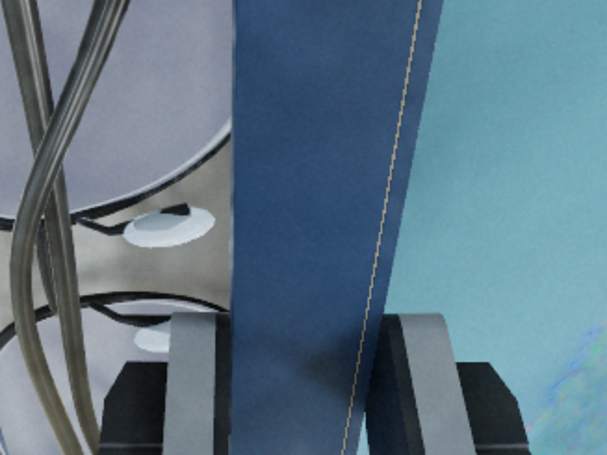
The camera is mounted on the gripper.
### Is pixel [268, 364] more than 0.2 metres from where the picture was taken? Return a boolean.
false

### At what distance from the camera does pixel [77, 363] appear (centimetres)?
11.3

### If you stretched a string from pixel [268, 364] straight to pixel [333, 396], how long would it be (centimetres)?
1.2

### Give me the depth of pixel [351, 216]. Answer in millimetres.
97

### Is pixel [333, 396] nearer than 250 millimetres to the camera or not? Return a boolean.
true

